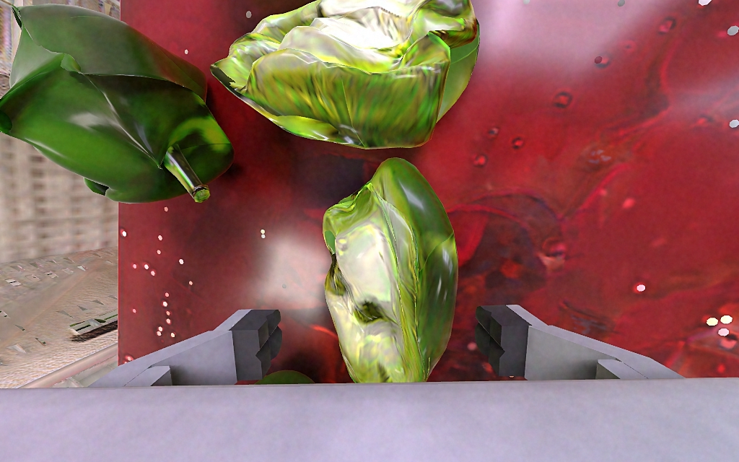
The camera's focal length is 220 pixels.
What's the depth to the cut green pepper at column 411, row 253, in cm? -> About 7.9 centimetres.
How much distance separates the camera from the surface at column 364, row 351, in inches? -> About 4.3 inches.
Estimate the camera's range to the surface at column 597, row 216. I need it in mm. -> About 110 millimetres.
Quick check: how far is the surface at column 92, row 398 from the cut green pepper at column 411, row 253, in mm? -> About 76 millimetres.
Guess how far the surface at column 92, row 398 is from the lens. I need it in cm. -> About 3.7 centimetres.
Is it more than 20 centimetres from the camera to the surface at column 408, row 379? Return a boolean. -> False
